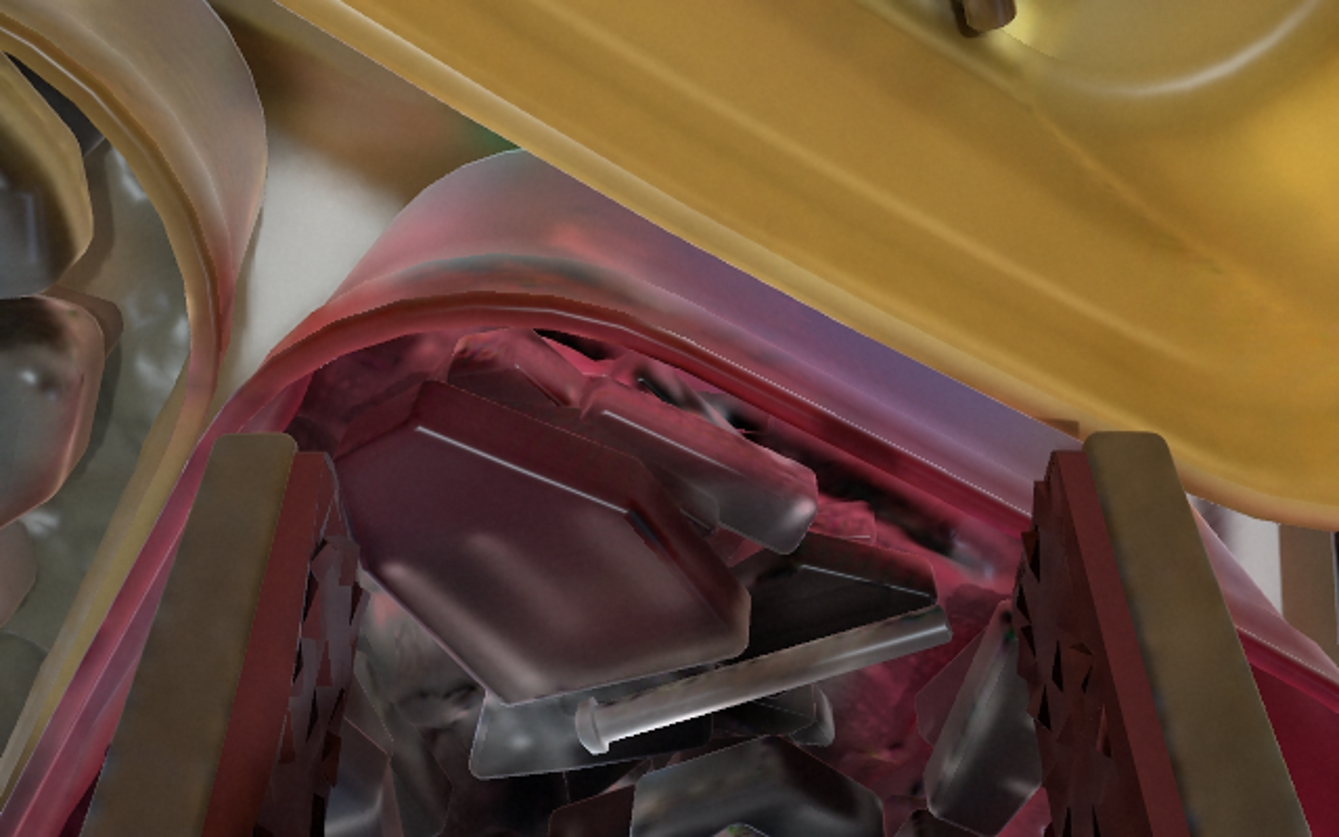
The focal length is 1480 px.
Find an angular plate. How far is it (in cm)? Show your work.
Position in the image: (555, 609)
Edge pixels: (383, 402), (662, 673)
Size in the image = sqrt((662 - 383)^2 + (673 - 402)^2) = 389 px
Real size: about 4.7 cm
Depth = focal length * real size / size in the image = 1480 * 4.7 / 389 = 17.9 cm
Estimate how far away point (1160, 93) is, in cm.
16.8
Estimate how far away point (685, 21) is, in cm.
12.4
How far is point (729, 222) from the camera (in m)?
0.101
